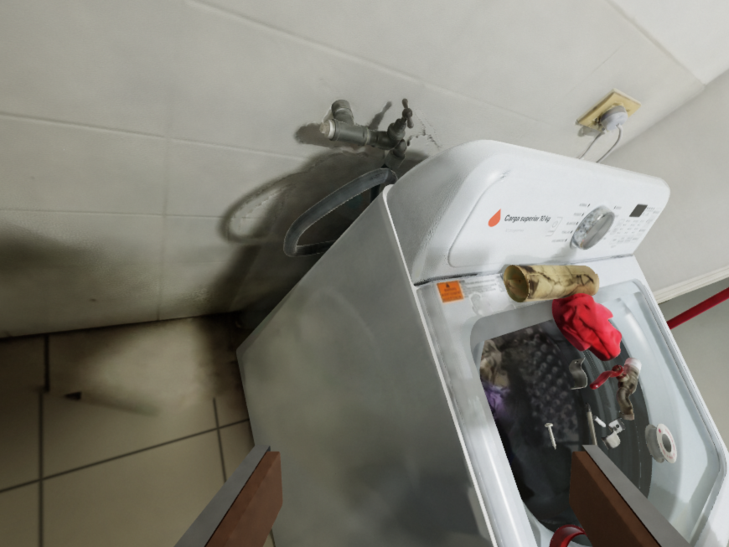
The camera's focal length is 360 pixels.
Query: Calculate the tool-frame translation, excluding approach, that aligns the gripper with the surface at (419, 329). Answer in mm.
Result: right 5, down 53
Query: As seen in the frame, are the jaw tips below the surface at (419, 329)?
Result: yes
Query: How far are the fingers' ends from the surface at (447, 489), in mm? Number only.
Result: 362
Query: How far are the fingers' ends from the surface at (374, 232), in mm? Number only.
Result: 392
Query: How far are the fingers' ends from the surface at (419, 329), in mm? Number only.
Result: 320
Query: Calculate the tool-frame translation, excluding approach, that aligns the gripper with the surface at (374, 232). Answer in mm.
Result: left 52, up 57
